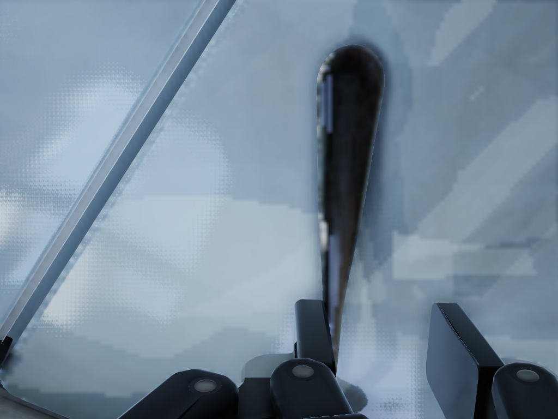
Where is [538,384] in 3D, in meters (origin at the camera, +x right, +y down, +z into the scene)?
(0.048, 0.033, 0.122)

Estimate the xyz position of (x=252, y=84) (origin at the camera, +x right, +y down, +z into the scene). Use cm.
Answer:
(-0.6, -2.9, 15.3)

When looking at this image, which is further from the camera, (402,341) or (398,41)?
(402,341)

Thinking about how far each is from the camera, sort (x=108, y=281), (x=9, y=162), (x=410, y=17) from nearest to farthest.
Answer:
(x=410, y=17), (x=9, y=162), (x=108, y=281)

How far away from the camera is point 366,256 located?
0.577 feet

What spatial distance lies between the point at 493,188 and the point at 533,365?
50 millimetres

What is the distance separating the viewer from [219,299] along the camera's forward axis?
7.31 inches

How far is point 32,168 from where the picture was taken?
0.17 m

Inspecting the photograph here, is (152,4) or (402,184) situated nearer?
(152,4)

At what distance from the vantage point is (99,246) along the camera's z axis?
17.7 centimetres

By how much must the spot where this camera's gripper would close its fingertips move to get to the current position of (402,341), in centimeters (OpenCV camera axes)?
(1.1, 0.6, 2.0)

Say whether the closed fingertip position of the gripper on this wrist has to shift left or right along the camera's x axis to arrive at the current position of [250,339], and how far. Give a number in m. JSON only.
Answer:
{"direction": "left", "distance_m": 0.033}

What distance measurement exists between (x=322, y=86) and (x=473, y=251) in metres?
0.06

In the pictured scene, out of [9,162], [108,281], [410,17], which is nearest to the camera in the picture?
[410,17]

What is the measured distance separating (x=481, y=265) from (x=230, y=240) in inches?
2.65

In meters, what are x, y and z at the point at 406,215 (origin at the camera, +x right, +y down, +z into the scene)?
(0.033, 0.002, 0.169)

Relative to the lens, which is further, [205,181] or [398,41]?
[205,181]

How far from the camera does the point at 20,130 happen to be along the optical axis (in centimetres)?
15.9

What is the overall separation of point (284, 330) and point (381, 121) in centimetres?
7.0

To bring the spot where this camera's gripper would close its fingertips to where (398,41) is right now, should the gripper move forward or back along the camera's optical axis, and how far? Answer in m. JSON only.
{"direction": "back", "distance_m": 0.026}

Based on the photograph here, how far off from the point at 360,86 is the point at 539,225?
2.42 inches

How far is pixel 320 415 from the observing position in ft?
0.36

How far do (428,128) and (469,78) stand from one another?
1.5 cm

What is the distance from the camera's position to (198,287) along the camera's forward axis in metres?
0.18

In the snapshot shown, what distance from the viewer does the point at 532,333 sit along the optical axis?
0.619 feet

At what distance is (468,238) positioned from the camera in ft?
0.56

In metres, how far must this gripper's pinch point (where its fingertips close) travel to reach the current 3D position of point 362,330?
0.02
